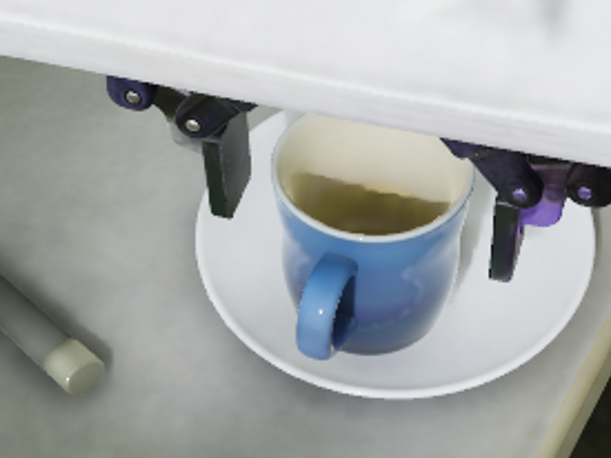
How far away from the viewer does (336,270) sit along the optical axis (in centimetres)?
42.1

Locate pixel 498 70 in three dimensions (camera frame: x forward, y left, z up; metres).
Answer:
(0.258, -0.035, 0.029)

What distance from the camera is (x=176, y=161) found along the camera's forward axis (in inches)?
21.64

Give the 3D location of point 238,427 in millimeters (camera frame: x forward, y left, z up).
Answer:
(471, 22, -66)

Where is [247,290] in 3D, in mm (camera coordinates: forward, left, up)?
(494, 20, -21)

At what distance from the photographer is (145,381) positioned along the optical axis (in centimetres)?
48.5

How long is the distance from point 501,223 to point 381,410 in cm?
9.1

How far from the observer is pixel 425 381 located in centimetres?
46.5

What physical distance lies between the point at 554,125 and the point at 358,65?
1.47 inches

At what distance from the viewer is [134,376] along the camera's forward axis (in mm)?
486

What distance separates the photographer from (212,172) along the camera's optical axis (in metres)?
0.439

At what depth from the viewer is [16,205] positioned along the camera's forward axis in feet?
1.768

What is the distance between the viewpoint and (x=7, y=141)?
0.561 metres

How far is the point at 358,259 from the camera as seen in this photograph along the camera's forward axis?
1.403 ft
